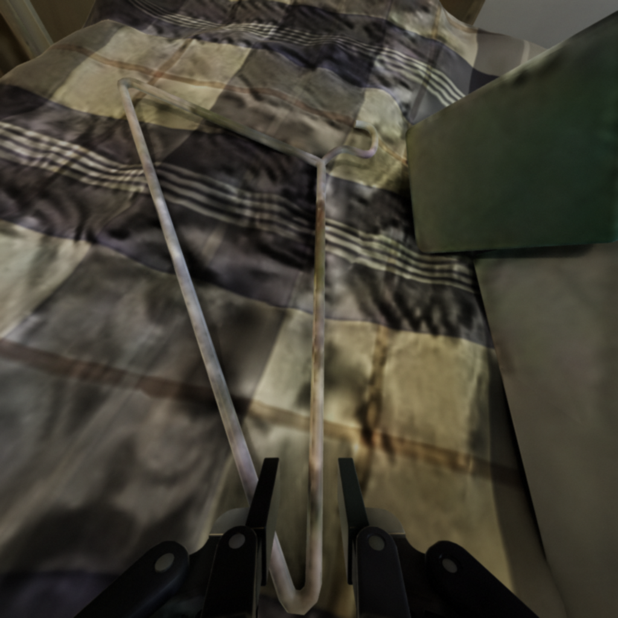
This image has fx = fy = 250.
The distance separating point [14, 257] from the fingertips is 24 centimetres.
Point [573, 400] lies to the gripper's right.
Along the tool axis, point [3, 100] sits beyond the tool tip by 14 centimetres.
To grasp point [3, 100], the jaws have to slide left.
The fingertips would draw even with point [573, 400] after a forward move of 3 centimetres.
